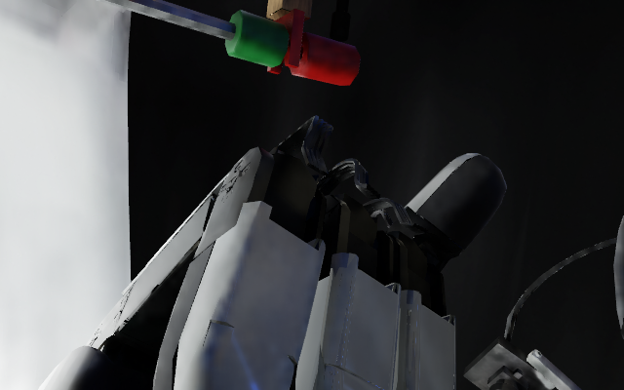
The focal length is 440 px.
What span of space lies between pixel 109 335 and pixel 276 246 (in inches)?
1.98

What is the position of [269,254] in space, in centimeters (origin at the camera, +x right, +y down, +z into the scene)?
(-0.6, 0.9, 6.4)

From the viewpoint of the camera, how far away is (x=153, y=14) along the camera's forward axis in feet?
0.580

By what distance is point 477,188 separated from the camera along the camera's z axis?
0.411 ft

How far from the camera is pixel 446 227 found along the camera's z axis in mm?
126

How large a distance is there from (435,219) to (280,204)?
0.214 ft

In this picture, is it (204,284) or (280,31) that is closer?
(204,284)

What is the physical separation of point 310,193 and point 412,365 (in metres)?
0.036

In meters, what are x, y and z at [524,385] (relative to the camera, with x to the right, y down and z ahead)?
(0.120, 0.108, 0.247)

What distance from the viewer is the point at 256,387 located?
0.175 ft

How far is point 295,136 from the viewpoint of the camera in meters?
0.097

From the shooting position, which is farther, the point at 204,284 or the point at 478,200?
the point at 478,200

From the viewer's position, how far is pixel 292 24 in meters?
0.201

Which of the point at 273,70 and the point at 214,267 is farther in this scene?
the point at 273,70

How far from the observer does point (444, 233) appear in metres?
0.129

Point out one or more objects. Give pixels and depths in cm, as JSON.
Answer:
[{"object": "green-handled rod", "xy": [249, 29], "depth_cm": 19.1}, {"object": "red cylinder", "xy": [340, 63], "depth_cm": 21.8}]

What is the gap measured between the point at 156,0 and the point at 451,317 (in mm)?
163

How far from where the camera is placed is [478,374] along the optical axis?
0.265m
